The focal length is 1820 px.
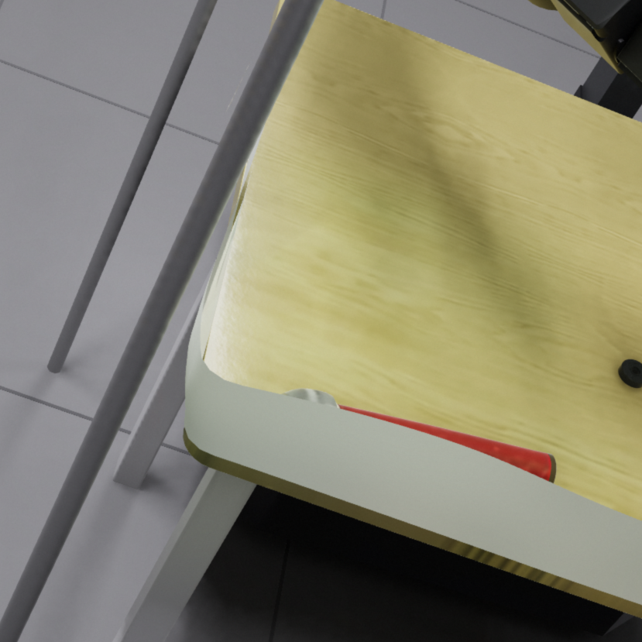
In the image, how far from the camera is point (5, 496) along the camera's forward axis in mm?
2217

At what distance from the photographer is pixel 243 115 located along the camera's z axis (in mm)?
1059

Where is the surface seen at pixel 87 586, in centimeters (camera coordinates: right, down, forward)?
(-28.0, 31.9, 217.8)

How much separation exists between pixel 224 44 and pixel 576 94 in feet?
2.990

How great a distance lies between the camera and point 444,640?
2323 millimetres

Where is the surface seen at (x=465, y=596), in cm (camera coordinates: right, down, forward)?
(19.0, 36.2, 238.2)

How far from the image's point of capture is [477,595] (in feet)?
7.668

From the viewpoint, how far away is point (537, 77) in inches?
125.79

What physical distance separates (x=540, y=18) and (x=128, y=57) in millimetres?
861

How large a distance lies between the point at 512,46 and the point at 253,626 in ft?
4.537

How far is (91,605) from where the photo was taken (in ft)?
7.097

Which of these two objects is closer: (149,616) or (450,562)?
(149,616)

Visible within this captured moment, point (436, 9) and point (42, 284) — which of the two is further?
point (436, 9)

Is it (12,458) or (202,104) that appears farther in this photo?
(202,104)

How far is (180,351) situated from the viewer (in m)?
2.106

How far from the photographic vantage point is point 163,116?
2041 millimetres

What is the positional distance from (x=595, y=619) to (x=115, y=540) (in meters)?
0.631
